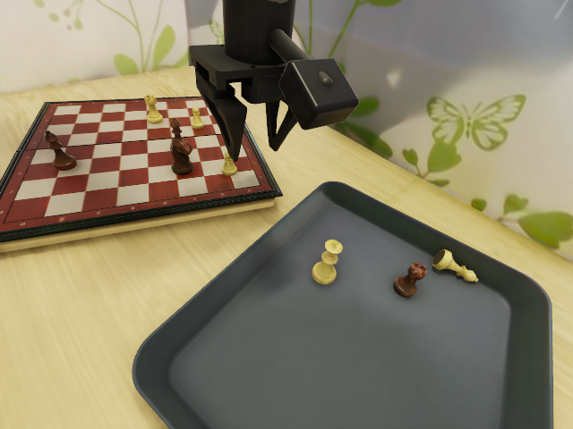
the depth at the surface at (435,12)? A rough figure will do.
The range from the camera to the surface at (435,12) is 35 centimetres.
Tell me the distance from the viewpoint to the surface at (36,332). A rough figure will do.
The surface at (36,332) has a depth from the camera of 24 centimetres.
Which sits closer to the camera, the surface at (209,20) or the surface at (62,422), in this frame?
Of the surface at (209,20) and the surface at (62,422), the shallower in depth is the surface at (62,422).
